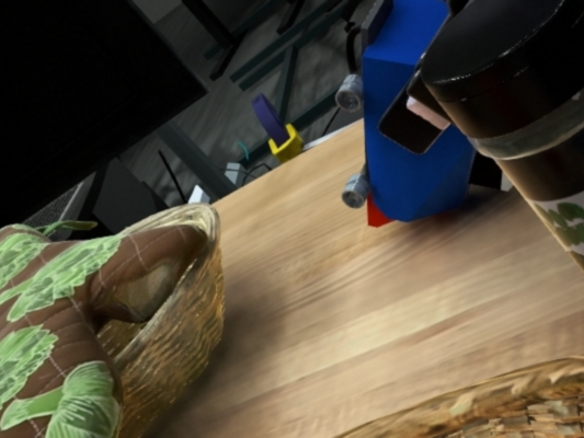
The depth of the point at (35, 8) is 169 centimetres.
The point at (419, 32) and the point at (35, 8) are 136 centimetres apart.
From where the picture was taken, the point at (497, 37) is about 26 centimetres away.
